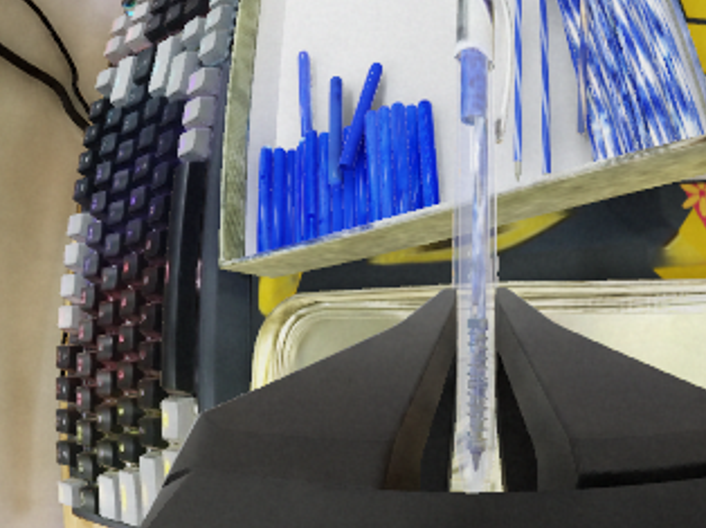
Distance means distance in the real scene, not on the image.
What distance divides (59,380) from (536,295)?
27.9 cm

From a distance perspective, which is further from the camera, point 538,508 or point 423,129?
point 423,129

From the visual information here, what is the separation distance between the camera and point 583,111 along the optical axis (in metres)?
0.181

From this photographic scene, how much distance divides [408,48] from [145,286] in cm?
17.8

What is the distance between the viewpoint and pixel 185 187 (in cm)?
27.8

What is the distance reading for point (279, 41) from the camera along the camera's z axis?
299 millimetres

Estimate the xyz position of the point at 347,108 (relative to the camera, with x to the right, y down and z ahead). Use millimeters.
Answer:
(-4, -73, 259)

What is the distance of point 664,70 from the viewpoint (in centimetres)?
16.7

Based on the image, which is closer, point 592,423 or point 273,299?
point 592,423

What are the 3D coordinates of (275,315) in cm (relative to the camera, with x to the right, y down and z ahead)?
(-3.4, 2.3, 24.5)

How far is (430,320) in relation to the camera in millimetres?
85

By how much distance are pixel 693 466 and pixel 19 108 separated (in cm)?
52.1

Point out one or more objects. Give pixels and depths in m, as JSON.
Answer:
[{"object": "pen", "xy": [471, 25], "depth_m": 0.125}]

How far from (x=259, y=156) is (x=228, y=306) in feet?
0.241

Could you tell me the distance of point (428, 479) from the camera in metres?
0.092

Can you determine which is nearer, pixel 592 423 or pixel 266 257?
pixel 592 423

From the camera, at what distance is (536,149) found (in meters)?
0.199

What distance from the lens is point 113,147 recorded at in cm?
32.6
